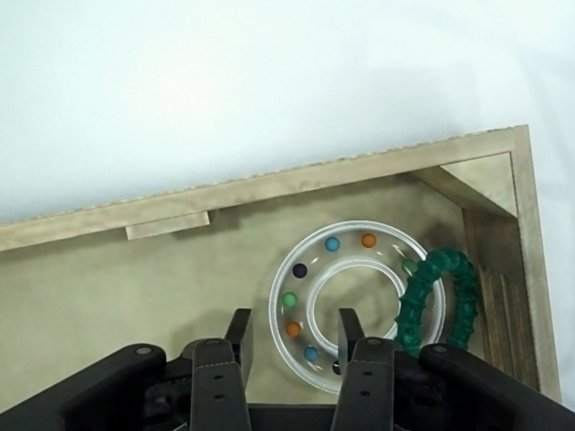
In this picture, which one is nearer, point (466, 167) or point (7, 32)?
point (466, 167)

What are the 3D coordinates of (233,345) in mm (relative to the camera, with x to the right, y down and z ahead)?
(-17, 42, 145)

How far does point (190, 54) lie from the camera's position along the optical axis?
8.30 inches

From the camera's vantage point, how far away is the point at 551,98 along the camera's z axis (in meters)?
0.22

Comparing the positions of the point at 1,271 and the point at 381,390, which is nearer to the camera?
the point at 381,390

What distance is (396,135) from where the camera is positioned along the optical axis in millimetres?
221

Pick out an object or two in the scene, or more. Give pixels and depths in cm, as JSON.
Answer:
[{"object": "clear ring", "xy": [284, 305], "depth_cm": 20.1}, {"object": "dark green ring", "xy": [443, 258], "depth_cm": 19.6}]

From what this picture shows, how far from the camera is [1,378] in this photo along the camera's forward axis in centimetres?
21.8

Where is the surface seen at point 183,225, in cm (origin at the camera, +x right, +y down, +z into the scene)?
(-3.8, 0.4, 16.5)

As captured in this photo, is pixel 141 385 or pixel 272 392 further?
pixel 272 392

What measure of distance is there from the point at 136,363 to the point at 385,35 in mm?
179

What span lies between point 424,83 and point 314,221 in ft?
0.28

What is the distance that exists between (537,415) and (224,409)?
0.07 meters

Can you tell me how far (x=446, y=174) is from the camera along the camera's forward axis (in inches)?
6.92

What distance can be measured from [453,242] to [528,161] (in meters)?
0.07

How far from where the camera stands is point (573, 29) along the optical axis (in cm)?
22.1

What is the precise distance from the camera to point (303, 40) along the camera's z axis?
21.3cm

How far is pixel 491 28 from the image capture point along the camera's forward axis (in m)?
0.22
